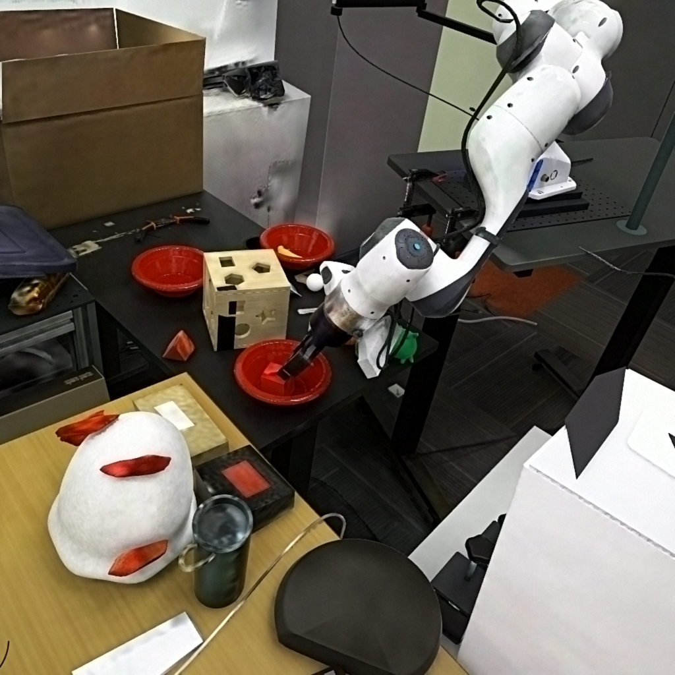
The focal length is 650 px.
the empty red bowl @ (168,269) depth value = 57.8 inches
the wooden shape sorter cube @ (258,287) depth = 48.1 inches
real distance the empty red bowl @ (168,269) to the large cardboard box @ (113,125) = 14.8 inches
